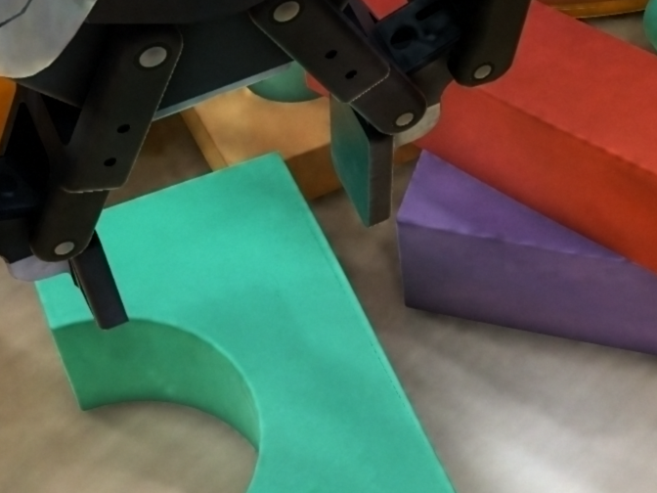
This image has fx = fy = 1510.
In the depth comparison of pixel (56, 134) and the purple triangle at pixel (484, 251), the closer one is pixel (56, 134).
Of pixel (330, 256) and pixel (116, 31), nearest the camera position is pixel (116, 31).
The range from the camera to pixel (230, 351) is 38.0 cm.
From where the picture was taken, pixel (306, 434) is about 36.2 cm away.
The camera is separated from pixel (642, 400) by 40.4 cm.
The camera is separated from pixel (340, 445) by 35.9 cm.
